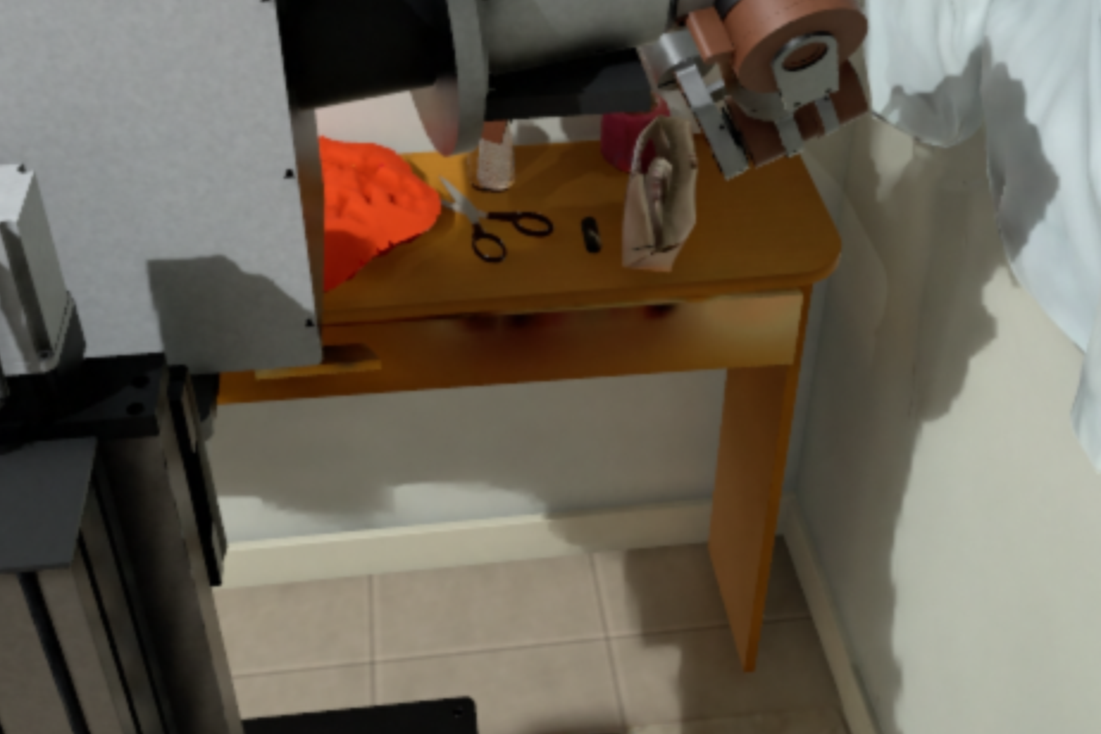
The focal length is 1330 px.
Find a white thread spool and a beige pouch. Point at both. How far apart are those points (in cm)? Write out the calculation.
White thread spool: pixel (501, 158), depth ~ 146.6 cm
Beige pouch: pixel (685, 163), depth ~ 146.5 cm
Offset in the image plane ~ 20.3 cm
Depth offset = 146.6 - 146.5 = 0.1 cm
Total distance = sqrt(offset in the image plane**2 + depth offset**2) = sqrt(20.3**2 + 0.1**2) = 20.3 cm
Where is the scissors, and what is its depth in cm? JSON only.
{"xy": [463, 201], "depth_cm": 155.4}
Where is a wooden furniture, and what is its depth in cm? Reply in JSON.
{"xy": [716, 325], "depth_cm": 147.1}
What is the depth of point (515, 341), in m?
1.456
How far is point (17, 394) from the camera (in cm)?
63.7
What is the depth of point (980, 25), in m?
1.195
